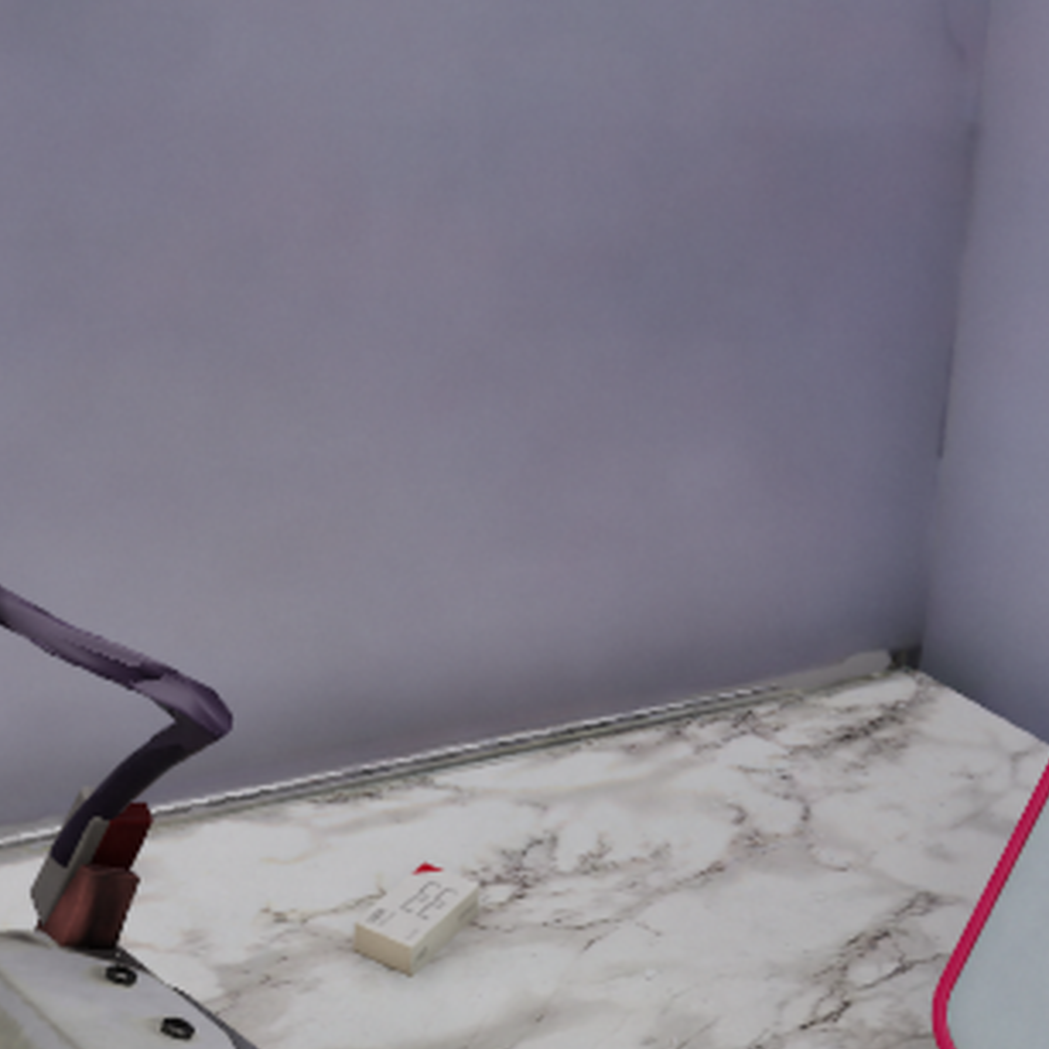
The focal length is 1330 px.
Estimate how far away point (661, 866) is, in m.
0.634
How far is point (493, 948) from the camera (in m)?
0.570
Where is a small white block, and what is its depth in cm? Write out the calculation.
Pixel: (415, 937)
Edges: (370, 959), (462, 878)
Apparent size = sqrt((462 - 370)**2 + (959 - 878)**2) = 123 px
Physical size ~ 5.4 cm
Distance from the camera = focal length * physical size / apparent size = 1330 * 5.4 / 123 = 58.4 cm
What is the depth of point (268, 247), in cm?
65.6
